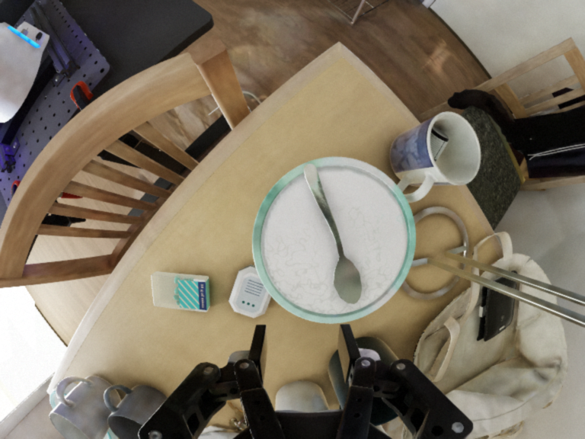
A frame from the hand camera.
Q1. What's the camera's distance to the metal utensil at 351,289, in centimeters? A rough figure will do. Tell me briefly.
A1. The metal utensil at 351,289 sits 23 centimeters from the camera.

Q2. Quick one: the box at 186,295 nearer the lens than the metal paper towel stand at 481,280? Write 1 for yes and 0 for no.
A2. 0

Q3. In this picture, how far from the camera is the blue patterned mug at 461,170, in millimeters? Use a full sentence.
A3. From where the picture was taken, the blue patterned mug at 461,170 is about 241 millimeters away.

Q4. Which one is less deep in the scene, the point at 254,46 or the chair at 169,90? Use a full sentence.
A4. Of the point at 254,46 and the chair at 169,90, the shallower in depth is the chair at 169,90.

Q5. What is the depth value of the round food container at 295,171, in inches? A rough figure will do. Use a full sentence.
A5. The camera is separated from the round food container at 295,171 by 9 inches.

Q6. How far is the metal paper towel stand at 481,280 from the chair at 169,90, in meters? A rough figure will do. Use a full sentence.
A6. A straight line from the metal paper towel stand at 481,280 to the chair at 169,90 would be 0.37 meters long.

